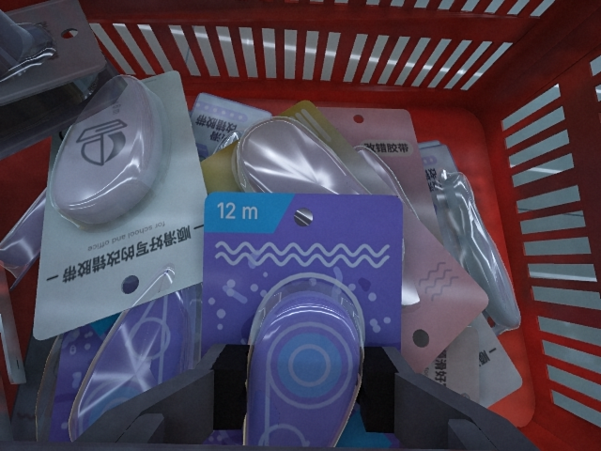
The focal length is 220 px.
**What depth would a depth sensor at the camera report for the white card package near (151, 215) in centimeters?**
9.7 cm.

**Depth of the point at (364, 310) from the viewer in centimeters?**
8.3 cm.

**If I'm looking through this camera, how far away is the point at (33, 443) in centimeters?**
3.4 cm.

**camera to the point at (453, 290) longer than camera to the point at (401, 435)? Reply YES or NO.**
YES.

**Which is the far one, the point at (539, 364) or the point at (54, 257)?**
The point at (539, 364).

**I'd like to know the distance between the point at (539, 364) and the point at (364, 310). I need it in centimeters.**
16.2 cm.

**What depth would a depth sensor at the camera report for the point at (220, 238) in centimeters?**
8.4 cm.

